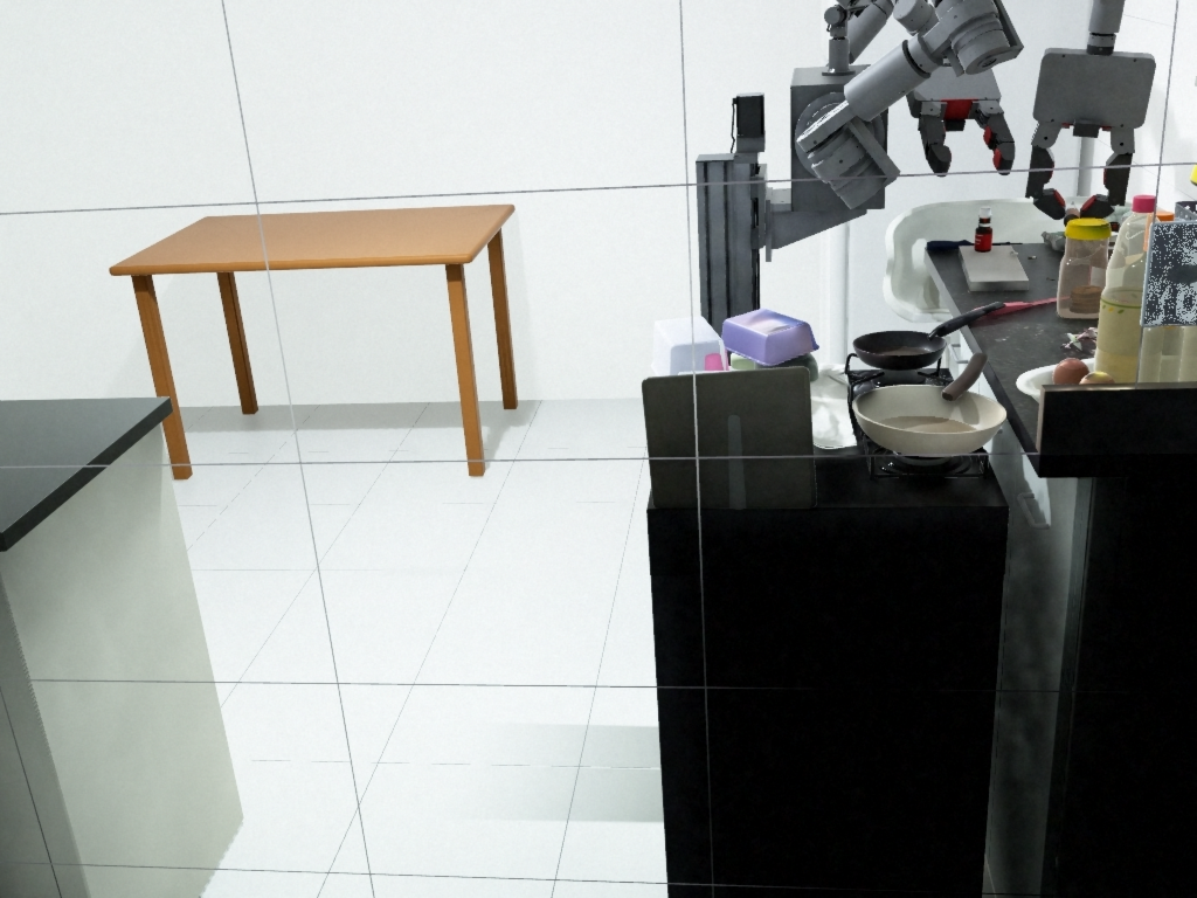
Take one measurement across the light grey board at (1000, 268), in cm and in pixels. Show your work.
True size ≈ 10.4 cm
Opposite edges: (963, 268), (1022, 268)
Size in pixels = 1022 - 963 = 59 px
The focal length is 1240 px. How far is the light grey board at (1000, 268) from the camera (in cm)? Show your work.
Distance from the camera = focal length * true size / size in pixels = 1240 * 10.4 / 59 = 218.6 cm
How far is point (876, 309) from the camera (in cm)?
380.0
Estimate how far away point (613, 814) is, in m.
2.54
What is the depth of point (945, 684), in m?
1.71
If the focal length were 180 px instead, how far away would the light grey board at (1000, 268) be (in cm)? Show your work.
Distance from the camera = focal length * true size / size in pixels = 180 * 10.4 / 59 = 31.7 cm
